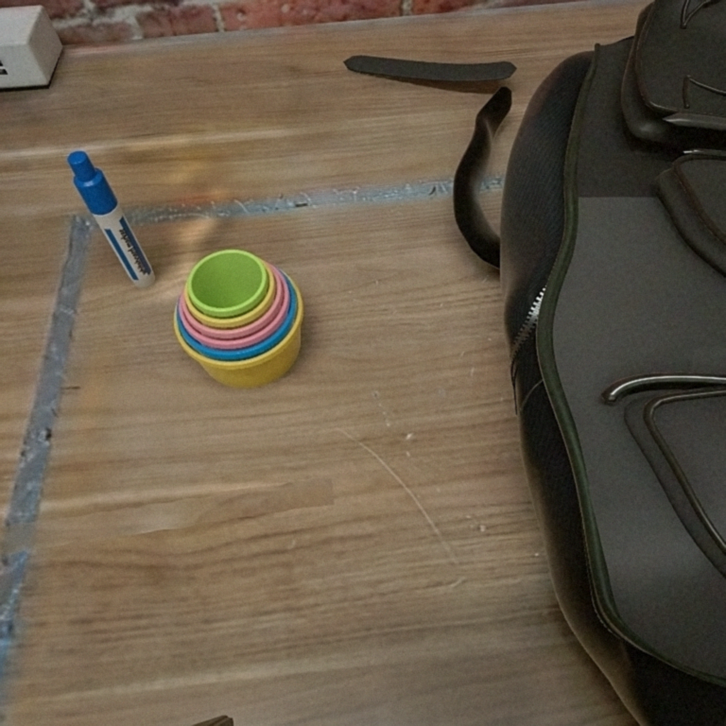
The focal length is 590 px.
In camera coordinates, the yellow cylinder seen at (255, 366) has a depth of 38.0 centimeters.
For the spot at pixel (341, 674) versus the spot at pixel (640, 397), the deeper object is the spot at pixel (341, 674).
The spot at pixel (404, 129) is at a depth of 54.6 centimeters.
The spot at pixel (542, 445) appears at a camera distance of 29.1 centimeters.
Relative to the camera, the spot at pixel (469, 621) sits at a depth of 32.8 centimeters.
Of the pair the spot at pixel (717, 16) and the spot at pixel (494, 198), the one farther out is the spot at pixel (494, 198).
